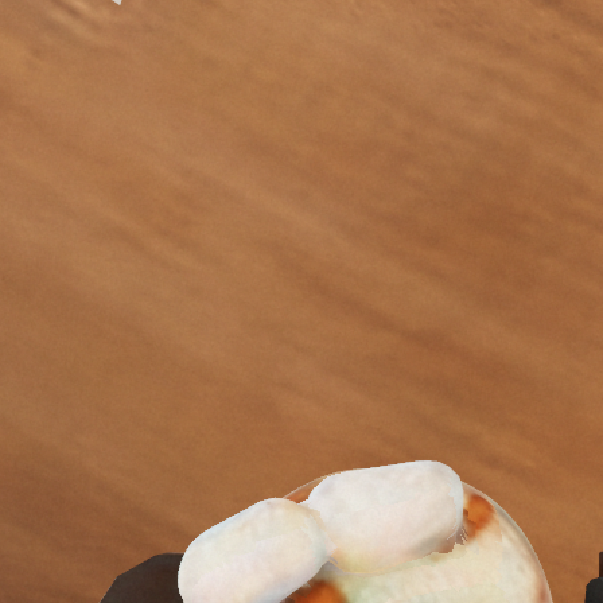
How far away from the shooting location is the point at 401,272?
0.243 meters

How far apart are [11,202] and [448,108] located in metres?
0.072

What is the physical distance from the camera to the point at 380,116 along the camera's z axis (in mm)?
236

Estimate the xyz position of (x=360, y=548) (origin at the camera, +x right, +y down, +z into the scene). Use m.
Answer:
(0.006, 0.024, 0.143)

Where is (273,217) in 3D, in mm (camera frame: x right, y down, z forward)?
(-4, -14, 240)

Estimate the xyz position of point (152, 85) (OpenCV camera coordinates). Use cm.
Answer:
(-2.3, -3.4, 23.4)

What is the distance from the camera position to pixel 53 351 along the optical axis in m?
0.247

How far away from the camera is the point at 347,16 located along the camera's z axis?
0.759 feet

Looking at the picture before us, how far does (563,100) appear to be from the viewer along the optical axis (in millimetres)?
235

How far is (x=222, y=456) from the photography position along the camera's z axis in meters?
0.253

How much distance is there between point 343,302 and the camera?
245mm

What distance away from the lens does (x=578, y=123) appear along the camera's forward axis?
236 mm

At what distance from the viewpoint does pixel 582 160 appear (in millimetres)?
238

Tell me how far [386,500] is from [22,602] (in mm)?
137
